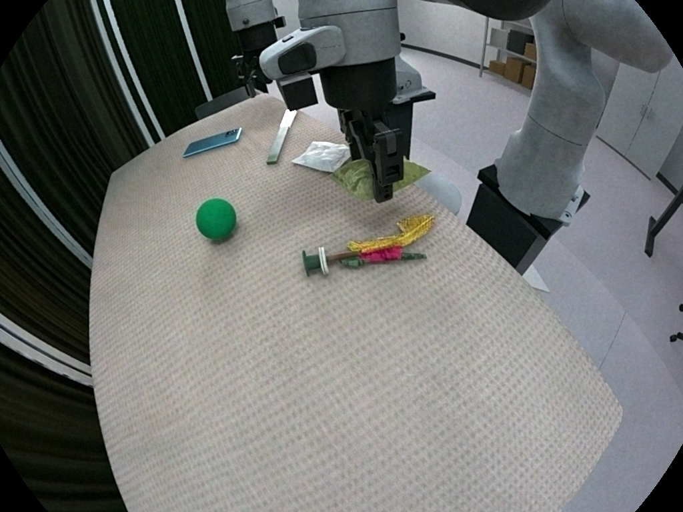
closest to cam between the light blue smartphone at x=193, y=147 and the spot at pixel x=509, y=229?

Pretty sure it's the spot at pixel x=509, y=229.

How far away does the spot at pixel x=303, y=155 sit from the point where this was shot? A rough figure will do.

It's roughly 0.49 m from the lens.

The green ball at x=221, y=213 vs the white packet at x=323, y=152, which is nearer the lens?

It's the green ball.

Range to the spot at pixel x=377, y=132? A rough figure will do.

That's 0.23 m.

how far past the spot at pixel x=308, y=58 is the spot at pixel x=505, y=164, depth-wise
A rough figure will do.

I'd say 0.21 m.

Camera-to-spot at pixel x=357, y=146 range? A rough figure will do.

The spot at pixel x=357, y=146 sits about 0.33 m away.

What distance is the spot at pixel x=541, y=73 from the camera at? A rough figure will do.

It's roughly 0.23 m from the lens.

